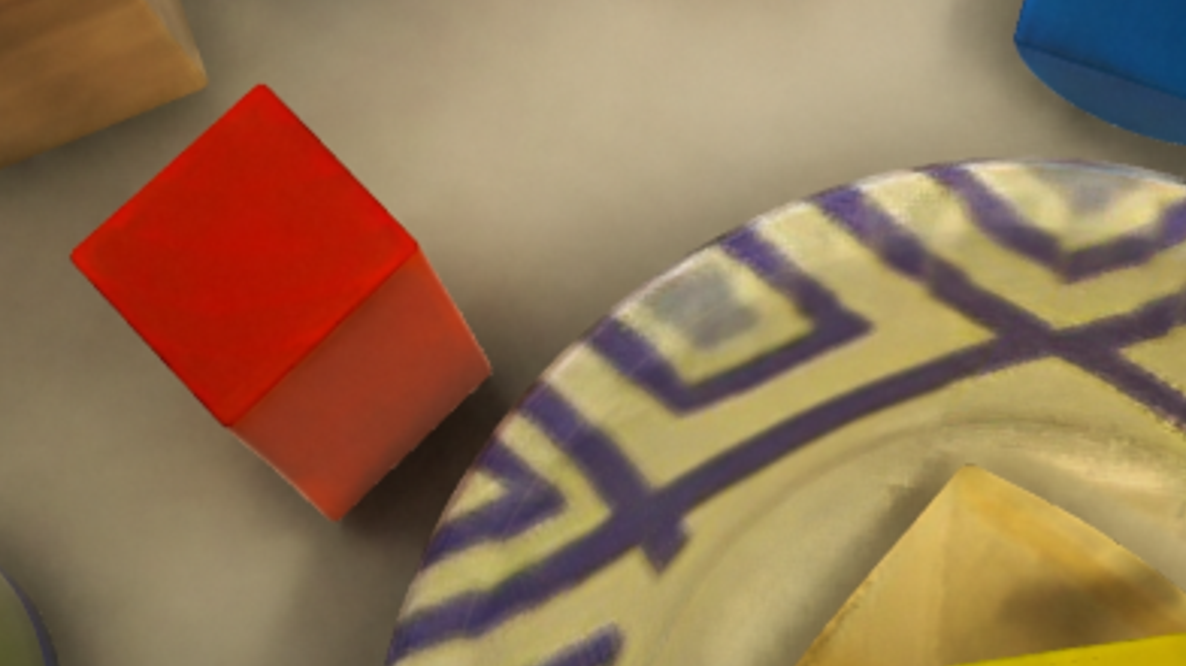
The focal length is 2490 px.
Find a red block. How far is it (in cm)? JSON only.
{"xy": [216, 295], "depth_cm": 27.8}
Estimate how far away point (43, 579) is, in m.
0.327
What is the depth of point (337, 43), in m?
0.354
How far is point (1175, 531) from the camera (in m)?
0.325
